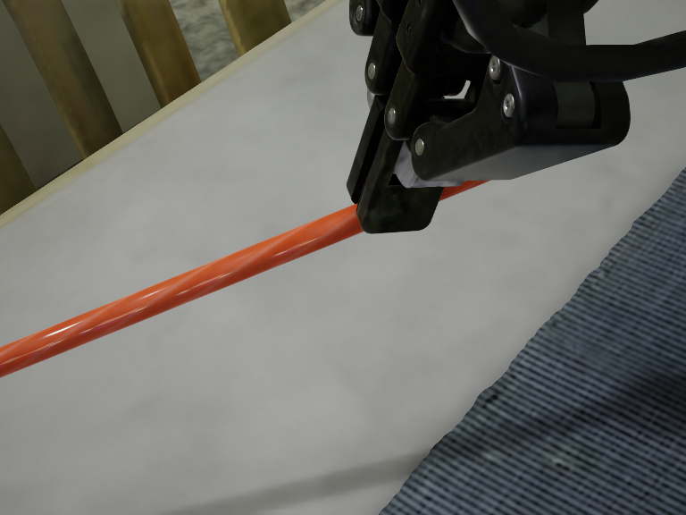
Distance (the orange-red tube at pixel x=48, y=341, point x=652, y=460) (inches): 7.5
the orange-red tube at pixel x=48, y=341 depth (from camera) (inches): 14.1
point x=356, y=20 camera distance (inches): 13.3
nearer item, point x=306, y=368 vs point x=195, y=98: point x=306, y=368
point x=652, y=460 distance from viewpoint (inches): 15.1
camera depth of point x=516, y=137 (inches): 10.1
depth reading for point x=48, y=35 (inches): 25.0
